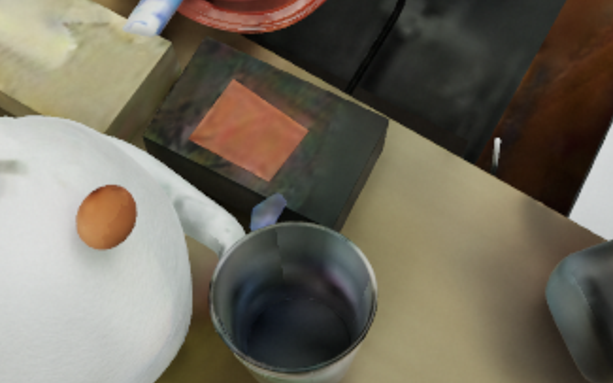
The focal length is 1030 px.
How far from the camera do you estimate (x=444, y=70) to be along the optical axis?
158.5 centimetres

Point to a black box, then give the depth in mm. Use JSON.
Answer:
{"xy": [253, 116], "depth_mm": 648}

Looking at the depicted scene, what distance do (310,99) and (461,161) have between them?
0.11m

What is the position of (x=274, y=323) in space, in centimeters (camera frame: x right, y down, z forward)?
(-2.0, 8.1, 64.0)

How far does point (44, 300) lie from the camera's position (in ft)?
1.50

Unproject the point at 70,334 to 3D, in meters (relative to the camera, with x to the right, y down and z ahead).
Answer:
(-0.108, 0.066, 0.470)

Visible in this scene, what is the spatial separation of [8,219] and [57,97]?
0.22 meters

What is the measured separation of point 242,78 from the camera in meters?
0.66

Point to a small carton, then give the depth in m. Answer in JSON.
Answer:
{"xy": [76, 63], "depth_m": 0.664}

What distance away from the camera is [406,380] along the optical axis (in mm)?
633

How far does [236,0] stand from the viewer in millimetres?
737

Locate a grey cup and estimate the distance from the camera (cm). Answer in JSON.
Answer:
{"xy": [319, 278], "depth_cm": 61.1}

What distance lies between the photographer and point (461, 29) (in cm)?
161.4

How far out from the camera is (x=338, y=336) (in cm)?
63.8

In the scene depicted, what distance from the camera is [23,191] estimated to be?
45.5 centimetres
